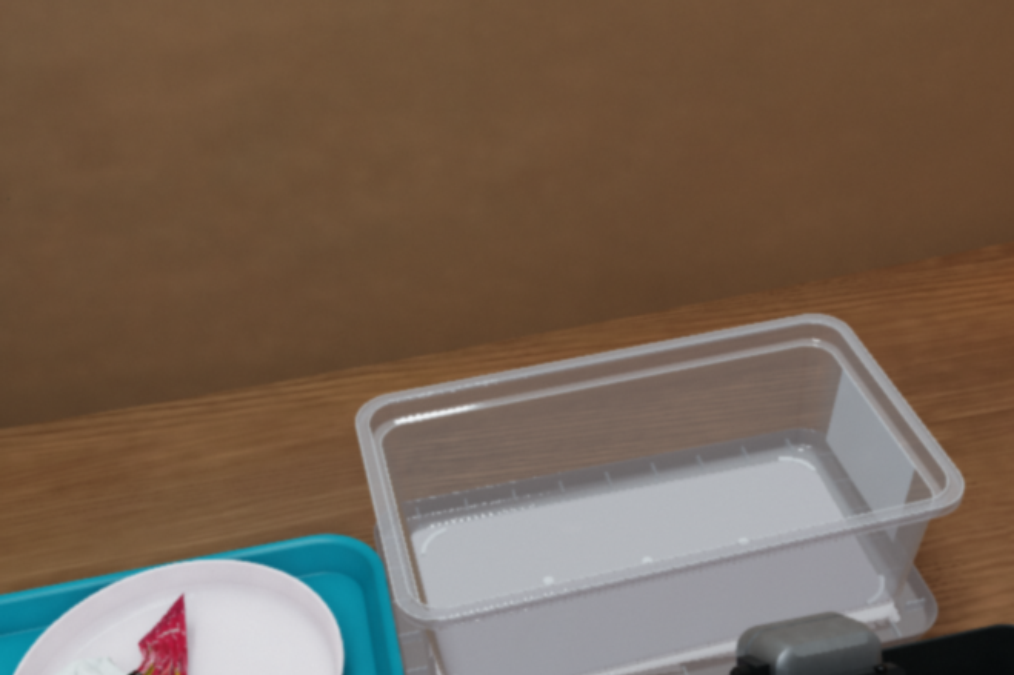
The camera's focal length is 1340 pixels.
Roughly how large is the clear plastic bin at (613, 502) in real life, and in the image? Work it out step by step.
Real size ≈ 31.6 cm
Edge pixels: (384, 559), (932, 435)
Size in pixels = √((932 - 384)² + (559 - 435)²) = 562 px
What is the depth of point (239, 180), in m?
0.898
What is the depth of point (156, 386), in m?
0.975
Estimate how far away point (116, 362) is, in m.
0.955
